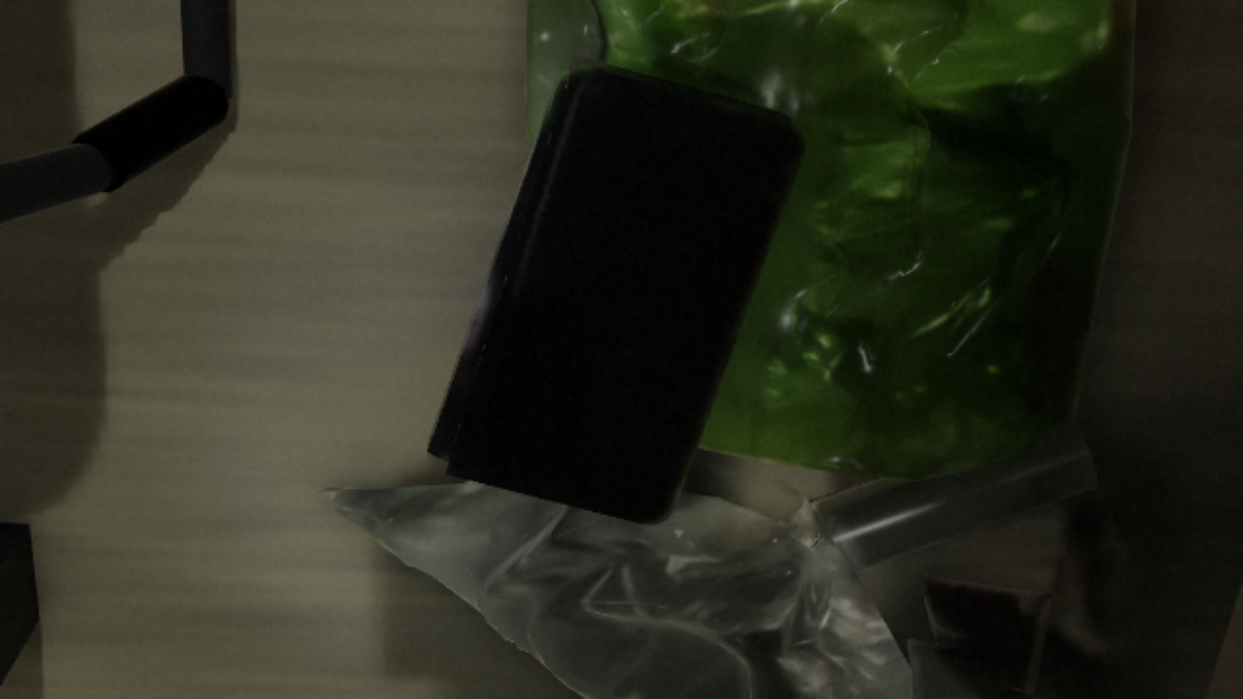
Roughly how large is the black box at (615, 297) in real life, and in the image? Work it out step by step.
Physical size ≈ 15.3 cm
Opposite edges: (544, 498), (690, 87)
Size in pixels = √((690 - 544)² + (498 - 87)²) = 436 px
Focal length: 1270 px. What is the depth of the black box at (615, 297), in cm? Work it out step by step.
Depth = focal length · physical size / size in pixels = 1270 · 15.3 / 436 = 44.6 cm
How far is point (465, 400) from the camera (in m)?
0.44
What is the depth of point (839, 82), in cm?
41.3
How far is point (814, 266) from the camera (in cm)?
45.4
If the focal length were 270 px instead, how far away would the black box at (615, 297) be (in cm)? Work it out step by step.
Depth = focal length · physical size / size in pixels = 270 · 15.3 / 436 = 9.5 cm
